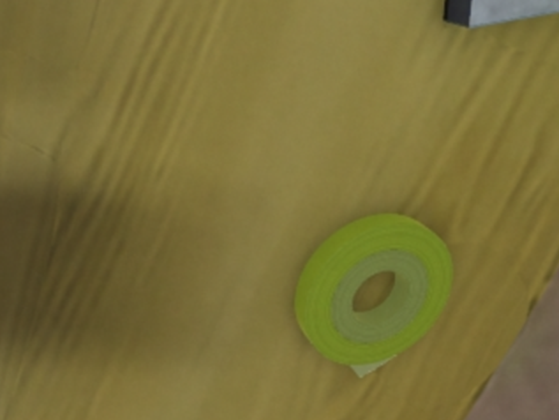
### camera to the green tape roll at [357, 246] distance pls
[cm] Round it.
Estimated at 28 cm.

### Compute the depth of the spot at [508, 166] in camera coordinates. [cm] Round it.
Approximately 31 cm.

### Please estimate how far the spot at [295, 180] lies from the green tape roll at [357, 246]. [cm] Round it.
4 cm or so.

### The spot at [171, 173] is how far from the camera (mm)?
It's about 250 mm away.

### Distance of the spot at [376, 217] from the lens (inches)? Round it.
11 in from the camera.

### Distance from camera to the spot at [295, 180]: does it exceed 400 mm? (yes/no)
No

